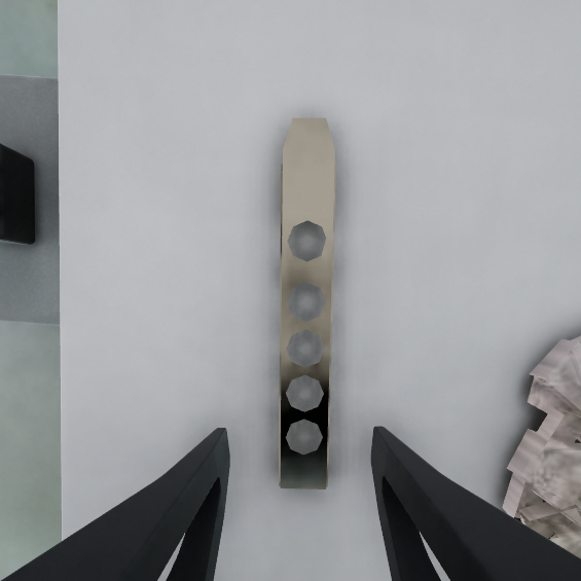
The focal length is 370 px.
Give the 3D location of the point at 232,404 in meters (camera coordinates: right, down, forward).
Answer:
(-0.021, 0.043, 0.126)

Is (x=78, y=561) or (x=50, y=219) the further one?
(x=50, y=219)

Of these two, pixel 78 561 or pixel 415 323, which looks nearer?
pixel 78 561

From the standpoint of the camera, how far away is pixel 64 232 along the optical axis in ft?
0.424

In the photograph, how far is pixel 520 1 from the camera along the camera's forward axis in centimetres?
12.7

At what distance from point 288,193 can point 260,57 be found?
0.045 metres

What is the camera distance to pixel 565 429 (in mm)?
118

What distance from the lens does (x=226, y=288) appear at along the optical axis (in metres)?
0.127

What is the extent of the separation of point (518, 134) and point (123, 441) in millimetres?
170

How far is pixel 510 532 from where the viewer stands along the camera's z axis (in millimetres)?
53

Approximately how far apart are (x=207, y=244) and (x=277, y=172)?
0.108 feet

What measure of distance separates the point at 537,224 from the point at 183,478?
131mm

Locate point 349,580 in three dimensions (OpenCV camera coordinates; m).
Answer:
(0.022, 0.111, 0.124)

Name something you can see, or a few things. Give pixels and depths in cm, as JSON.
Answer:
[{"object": "metal bracket", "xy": [314, 194], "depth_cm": 11.9}]

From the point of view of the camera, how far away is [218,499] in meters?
0.094

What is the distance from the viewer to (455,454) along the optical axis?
0.124 metres

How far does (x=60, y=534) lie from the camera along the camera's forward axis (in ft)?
2.970

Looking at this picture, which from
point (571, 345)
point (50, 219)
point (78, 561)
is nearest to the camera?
point (78, 561)
